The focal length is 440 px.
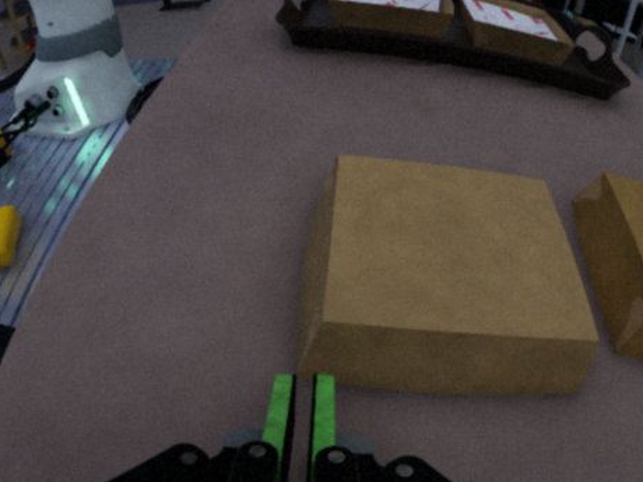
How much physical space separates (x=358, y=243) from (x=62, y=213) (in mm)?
392

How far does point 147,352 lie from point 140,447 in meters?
0.047

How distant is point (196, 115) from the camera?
336 millimetres

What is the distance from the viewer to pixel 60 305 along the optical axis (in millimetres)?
208

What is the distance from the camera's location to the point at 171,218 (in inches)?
10.02

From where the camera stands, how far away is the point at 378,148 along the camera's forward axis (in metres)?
0.310

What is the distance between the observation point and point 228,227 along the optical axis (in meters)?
0.251

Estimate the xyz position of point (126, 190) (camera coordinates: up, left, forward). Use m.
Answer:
(0.035, 0.129, 0.272)

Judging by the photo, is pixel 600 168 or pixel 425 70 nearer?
pixel 600 168

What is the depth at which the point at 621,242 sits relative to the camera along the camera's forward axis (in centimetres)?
21.9

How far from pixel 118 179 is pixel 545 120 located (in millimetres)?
362

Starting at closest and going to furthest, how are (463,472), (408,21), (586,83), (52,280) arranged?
(463,472)
(52,280)
(586,83)
(408,21)

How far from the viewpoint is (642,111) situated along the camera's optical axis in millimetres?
413

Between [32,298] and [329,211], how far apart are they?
6.80 inches

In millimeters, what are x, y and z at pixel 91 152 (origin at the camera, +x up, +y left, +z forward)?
(118, 297, 511)

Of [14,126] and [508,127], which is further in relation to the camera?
[14,126]

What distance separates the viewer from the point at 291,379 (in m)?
0.151
